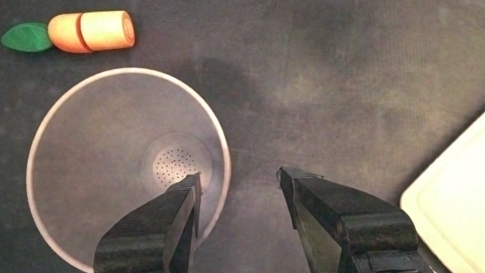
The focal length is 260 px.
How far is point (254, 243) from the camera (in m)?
0.248
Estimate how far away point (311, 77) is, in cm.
26.3
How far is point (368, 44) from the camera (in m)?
0.262
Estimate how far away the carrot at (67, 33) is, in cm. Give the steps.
Real span ≈ 13.4 cm
Endpoints: (1, 38), (133, 29)
Span in pixels = √((133 − 1)² + (38 − 29)²) = 132 px
Distance = focal length × real span / span in pixels = 260 × 13.4 / 132 = 26.4 cm
